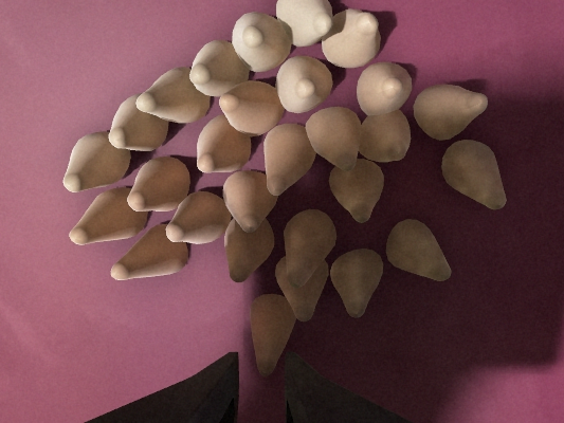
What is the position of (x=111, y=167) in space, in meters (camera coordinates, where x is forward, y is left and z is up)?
(0.135, 0.053, 0.014)

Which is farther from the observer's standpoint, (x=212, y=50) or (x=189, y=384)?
(x=212, y=50)

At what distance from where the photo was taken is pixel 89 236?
0.400 ft

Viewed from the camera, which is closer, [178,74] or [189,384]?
[189,384]

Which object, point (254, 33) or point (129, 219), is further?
point (129, 219)

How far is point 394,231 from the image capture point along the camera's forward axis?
157mm

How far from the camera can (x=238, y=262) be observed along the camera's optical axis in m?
0.126

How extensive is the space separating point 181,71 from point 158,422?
0.342 ft

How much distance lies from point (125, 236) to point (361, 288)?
80 mm

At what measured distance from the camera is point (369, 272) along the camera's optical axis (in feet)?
0.482

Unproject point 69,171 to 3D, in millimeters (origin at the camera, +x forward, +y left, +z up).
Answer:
(120, 59, 11)

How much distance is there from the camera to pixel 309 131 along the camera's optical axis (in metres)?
0.144

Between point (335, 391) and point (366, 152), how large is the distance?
0.078 m

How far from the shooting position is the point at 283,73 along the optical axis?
136mm

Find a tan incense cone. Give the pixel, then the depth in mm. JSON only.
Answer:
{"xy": [302, 236], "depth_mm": 142}

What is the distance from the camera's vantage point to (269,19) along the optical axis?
132 millimetres

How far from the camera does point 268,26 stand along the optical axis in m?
0.121
